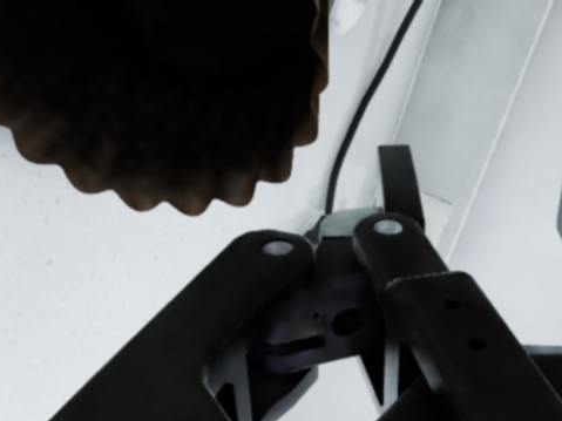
how far is the spot at <265, 141> in front of gripper along the direction its pointing
(Unit: mm) Just the number.
Answer:
80
Relative to my gripper, is the spot at <121, 92> on the left or the right?
Answer:
left
Depth reading at the spot at <121, 92> in mm? Just the number.
Answer:
268
Compute the distance along the gripper's forward axis from the finger tips to the spot at <230, 54>. (Unit: mm) Just the number.
Answer:
119
By how much, and which way, is the spot at <230, 54> off to the side of the gripper in mm? Just the number. Use signs: + is right.
Answer:
-71
